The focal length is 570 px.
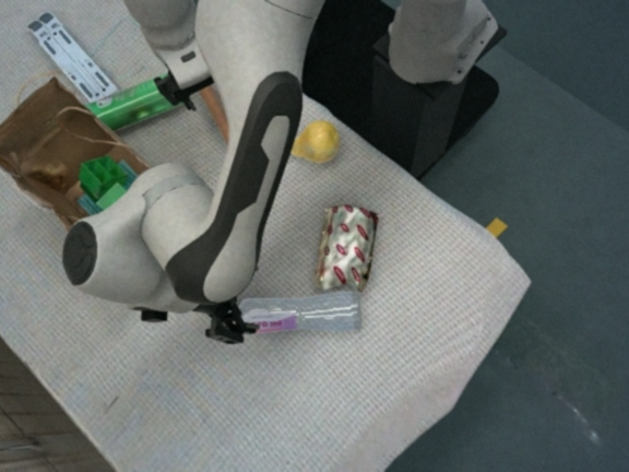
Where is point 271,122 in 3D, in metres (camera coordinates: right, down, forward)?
(-0.040, -0.104, 0.521)

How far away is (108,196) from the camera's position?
103.7 centimetres

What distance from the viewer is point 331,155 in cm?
104.9

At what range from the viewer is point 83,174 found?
106.1cm

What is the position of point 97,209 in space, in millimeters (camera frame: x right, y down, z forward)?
(-426, -52, 1099)

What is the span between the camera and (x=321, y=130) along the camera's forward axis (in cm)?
103.1

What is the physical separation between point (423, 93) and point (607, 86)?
108.3cm

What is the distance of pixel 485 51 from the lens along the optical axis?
1125 mm

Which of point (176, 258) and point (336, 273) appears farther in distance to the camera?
point (336, 273)

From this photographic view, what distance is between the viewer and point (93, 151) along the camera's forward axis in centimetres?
110.7

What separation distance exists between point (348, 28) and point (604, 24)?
2.855 ft

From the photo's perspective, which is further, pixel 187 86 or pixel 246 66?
pixel 187 86

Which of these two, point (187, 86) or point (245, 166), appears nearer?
point (245, 166)

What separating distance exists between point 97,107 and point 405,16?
1.976 ft

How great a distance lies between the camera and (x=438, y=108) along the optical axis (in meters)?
1.227

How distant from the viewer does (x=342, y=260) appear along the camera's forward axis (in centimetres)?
99.7

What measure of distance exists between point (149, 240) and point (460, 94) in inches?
35.03

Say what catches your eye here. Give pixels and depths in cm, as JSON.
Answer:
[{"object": "brown paper bag", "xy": [59, 149], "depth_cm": 104.1}, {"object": "white folded laptop stand", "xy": [85, 62], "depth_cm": 118.9}, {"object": "yellow pear", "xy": [319, 146], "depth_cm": 103.0}, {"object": "clear bottle", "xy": [336, 311], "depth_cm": 94.2}]
